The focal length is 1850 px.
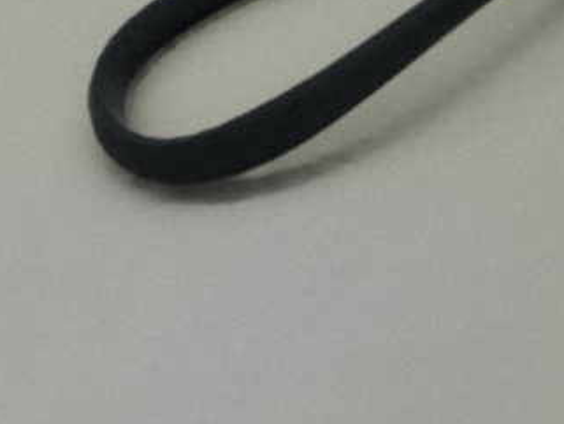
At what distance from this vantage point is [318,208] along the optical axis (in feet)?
1.083

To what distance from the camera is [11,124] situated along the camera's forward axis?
1.352ft

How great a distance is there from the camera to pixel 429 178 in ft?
1.064

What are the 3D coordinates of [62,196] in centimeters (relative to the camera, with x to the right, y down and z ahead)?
(-4.3, -0.3, 37.3)

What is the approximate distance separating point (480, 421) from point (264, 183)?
0.097m

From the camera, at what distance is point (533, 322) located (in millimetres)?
276

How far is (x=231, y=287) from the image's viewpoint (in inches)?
12.53

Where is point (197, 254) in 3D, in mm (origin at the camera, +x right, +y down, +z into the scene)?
(-15, 8, 332)

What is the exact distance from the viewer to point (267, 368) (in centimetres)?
29.3

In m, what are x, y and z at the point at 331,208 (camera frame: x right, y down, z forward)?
(0.009, -0.001, 0.328)

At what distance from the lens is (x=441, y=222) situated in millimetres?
310

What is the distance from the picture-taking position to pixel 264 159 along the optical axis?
34.2 centimetres

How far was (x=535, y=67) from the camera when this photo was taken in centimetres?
34.4
